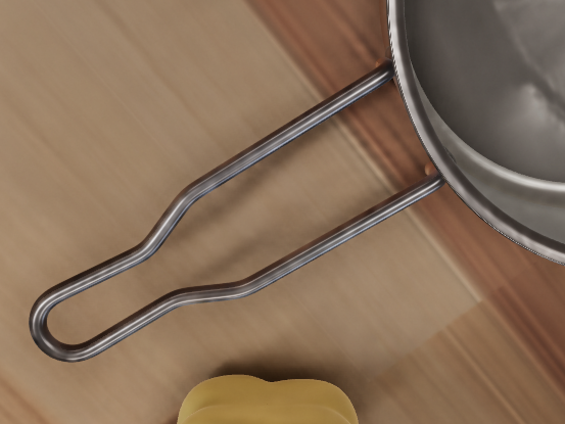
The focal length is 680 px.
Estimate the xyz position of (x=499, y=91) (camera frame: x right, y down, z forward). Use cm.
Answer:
(4.3, -2.4, 13.9)

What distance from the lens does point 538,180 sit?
0.476 feet

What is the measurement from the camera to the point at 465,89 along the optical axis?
138mm

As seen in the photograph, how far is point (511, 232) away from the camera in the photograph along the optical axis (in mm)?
117

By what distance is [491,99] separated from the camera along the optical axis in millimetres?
139

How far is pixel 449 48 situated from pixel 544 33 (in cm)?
1.9

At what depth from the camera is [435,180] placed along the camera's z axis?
115 millimetres

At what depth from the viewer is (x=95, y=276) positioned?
0.11 m

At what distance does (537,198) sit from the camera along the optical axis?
0.14m

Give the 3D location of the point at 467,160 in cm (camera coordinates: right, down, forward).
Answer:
(3.7, -1.0, 14.2)

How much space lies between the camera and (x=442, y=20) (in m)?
0.13

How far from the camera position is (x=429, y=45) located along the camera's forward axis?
0.443ft

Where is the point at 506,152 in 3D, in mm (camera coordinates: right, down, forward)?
(45, -12, 143)
